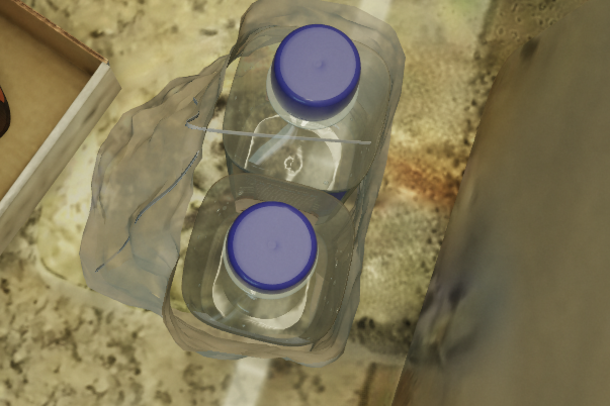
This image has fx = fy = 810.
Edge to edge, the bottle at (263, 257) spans 6.2 cm.
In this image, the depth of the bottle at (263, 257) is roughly 25.8 cm.
